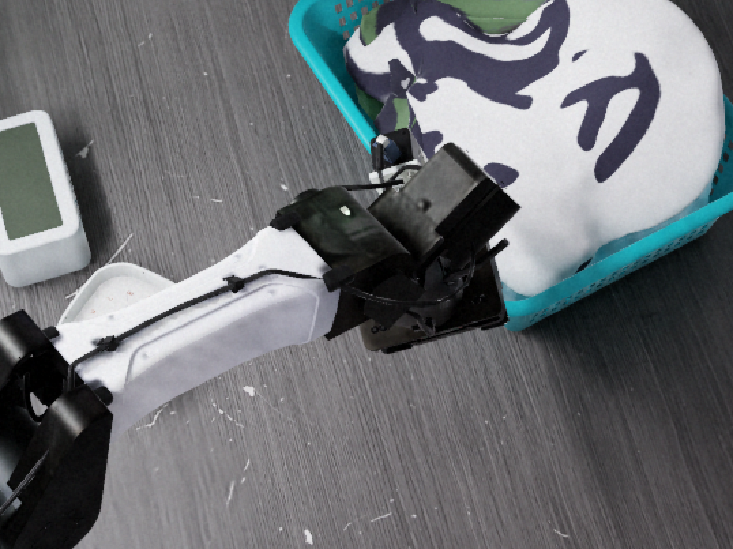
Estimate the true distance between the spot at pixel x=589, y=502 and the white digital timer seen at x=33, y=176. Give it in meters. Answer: about 0.53 metres
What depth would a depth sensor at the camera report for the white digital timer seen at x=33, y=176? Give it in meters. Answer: about 1.81 metres
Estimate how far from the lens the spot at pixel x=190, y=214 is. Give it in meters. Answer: about 1.84 metres
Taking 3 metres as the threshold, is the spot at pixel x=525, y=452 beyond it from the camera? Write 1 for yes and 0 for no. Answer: 0
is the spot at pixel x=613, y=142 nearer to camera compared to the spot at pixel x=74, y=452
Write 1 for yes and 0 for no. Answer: 0
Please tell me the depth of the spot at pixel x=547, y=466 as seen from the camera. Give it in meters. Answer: about 1.70 metres
